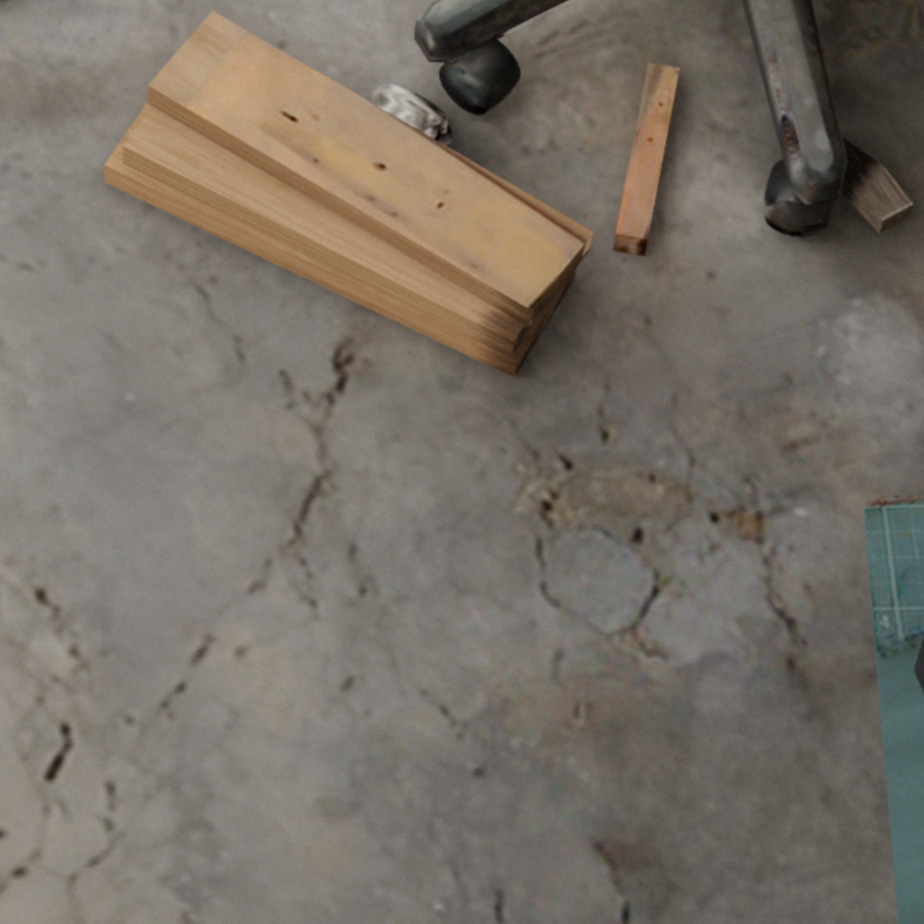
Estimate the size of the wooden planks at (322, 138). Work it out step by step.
Actual size ≈ 36.9 cm
Endpoints: (175, 52), (564, 281)
Apparent size = √((564 - 175)² + (281 - 52)²) = 451 px
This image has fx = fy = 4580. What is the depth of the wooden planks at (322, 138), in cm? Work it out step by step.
Distance from the camera = focal length × actual size / apparent size = 4580 × 36.9 / 451 = 374.7 cm
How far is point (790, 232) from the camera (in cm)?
368.0
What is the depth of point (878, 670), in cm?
346.9
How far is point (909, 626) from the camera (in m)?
3.489
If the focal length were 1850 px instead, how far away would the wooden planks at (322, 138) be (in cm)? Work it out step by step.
Distance from the camera = focal length × actual size / apparent size = 1850 × 36.9 / 451 = 151.4 cm
